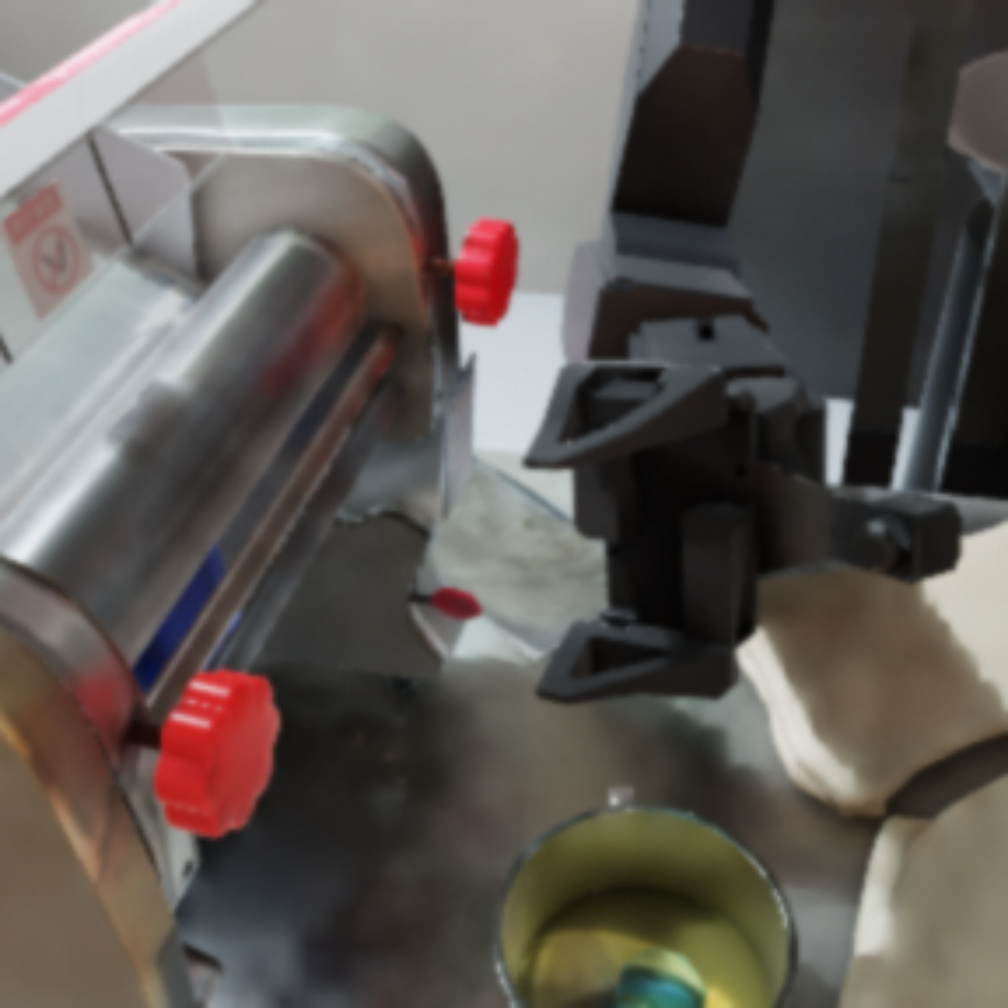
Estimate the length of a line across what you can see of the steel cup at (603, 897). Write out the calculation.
Physical size ≈ 13.0 cm
Edges: (497, 897), (786, 897)
Apparent size = 786 - 497 = 289 px
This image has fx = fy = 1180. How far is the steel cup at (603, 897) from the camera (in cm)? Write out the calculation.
Distance from the camera = focal length · physical size / apparent size = 1180 · 13.0 / 289 = 53.1 cm
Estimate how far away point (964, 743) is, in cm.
64.9
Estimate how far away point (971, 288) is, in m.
1.582
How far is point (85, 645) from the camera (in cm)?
32.5
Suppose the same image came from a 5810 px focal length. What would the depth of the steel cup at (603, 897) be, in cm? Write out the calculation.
Distance from the camera = focal length · physical size / apparent size = 5810 · 13.0 / 289 = 261.3 cm
